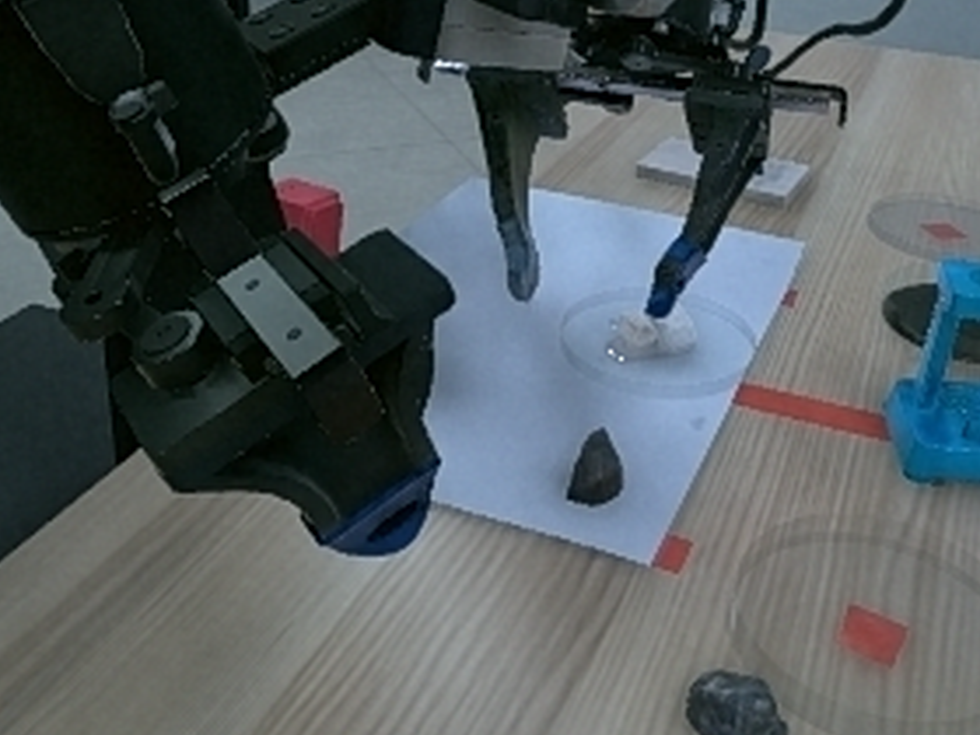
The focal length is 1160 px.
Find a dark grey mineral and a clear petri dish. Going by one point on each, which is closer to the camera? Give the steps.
Dark grey mineral: pixel (747, 715), depth ≈ 33.1 cm
Clear petri dish: pixel (901, 666), depth ≈ 36.6 cm
Compare the depths: 33.1 < 36.6
Closer: dark grey mineral
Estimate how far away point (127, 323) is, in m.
0.205
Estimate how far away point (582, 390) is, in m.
0.506
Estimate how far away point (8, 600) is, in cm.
37.6
